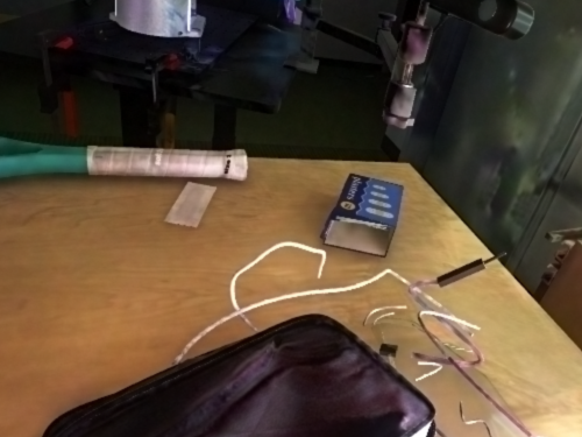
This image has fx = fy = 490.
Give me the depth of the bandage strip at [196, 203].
0.585 m
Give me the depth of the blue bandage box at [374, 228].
0.594 m
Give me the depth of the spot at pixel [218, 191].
0.620 m
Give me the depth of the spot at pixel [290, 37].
1.370 m
